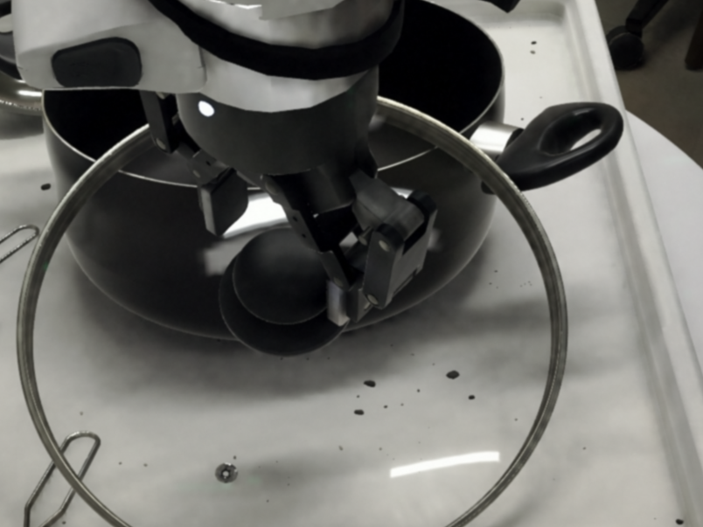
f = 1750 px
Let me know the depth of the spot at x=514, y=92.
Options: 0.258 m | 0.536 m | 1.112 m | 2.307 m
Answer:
1.112 m
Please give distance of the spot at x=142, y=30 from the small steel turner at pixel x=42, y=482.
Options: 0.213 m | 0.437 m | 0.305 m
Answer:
0.305 m
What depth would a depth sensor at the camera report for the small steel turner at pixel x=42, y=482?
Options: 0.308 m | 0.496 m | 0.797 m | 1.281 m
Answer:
0.797 m
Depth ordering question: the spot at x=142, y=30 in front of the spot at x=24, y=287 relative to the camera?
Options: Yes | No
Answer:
Yes
